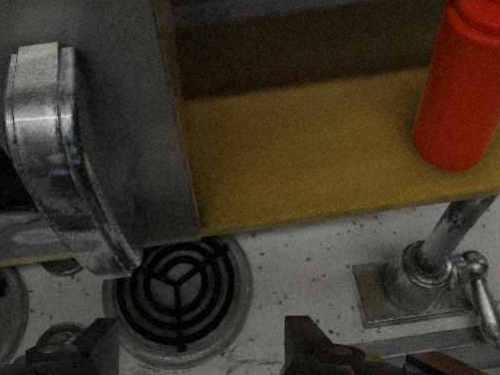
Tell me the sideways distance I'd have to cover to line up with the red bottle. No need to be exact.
Right 4 inches.

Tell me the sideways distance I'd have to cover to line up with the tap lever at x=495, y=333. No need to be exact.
Right 9 inches.

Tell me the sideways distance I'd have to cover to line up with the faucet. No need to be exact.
Right 6 inches.

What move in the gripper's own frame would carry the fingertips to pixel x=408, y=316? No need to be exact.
Right 6 inches; down 2 inches; forward 11 inches.

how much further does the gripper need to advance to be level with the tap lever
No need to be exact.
10 inches.

